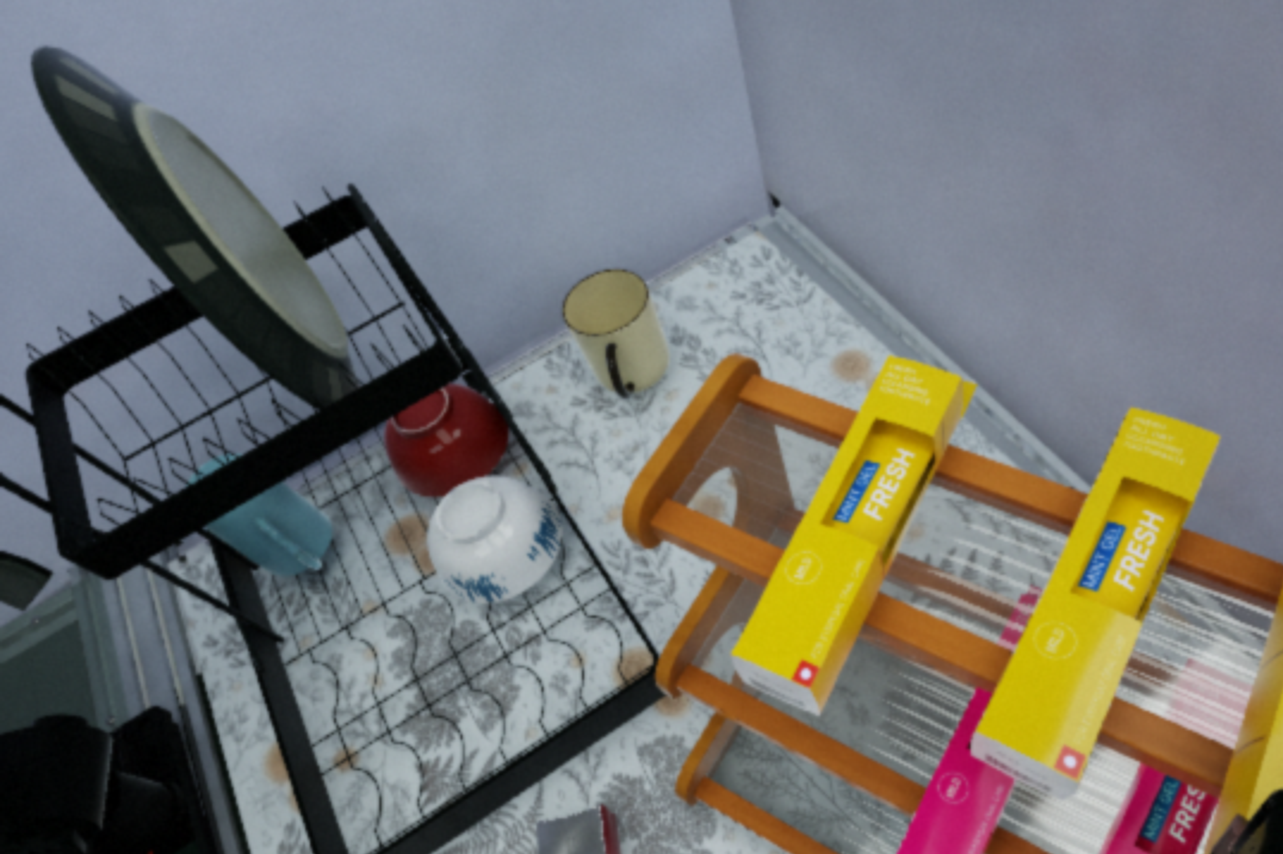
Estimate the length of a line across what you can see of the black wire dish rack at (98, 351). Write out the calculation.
Physical span ≈ 46.1 cm
Edge pixels: (152, 295), (498, 808)
Span in the image = √((498 - 152)² + (808 - 295)²) = 619 px
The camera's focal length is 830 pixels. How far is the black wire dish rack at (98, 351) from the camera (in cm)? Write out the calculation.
Depth = focal length · physical span / span in the image = 830 · 46.1 / 619 = 61.8 cm
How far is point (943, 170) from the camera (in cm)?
64.0
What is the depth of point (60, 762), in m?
0.56
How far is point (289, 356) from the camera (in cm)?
50.1
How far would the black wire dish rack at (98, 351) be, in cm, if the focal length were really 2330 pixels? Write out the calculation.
Depth = focal length · physical span / span in the image = 2330 · 46.1 / 619 = 173.5 cm
